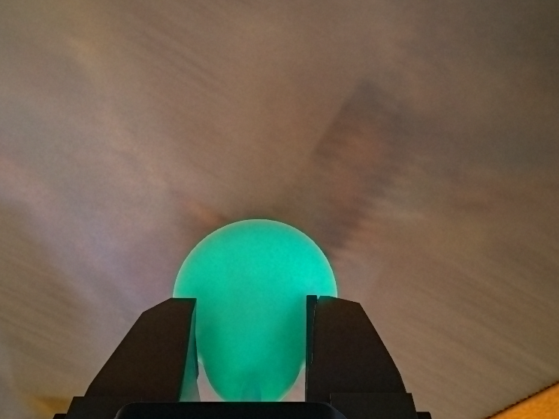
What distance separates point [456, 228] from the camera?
Close to 19.7 cm.
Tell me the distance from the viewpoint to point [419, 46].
Depth: 17.6 cm.
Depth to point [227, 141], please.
It's about 18.6 cm away.
